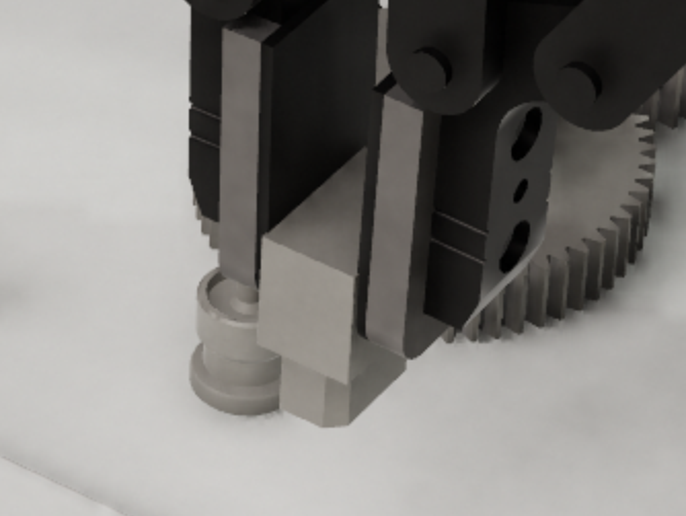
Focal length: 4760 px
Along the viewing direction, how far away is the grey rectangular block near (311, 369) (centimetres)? 54.6
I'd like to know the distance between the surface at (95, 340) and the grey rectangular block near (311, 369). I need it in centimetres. 8.5
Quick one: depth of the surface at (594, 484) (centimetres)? 60.8
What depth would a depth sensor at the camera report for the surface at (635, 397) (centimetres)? 62.2
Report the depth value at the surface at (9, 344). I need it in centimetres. 62.4
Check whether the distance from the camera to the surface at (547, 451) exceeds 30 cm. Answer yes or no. yes
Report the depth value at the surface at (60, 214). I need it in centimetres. 64.6
